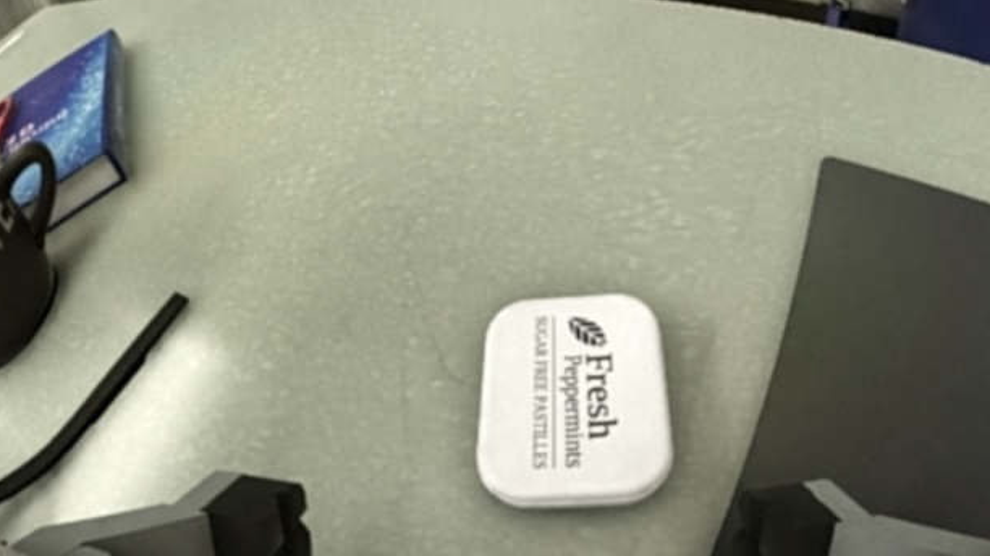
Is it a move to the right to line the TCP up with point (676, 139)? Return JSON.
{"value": true}
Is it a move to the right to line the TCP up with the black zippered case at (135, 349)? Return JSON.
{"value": false}
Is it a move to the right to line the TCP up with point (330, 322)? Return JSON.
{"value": false}
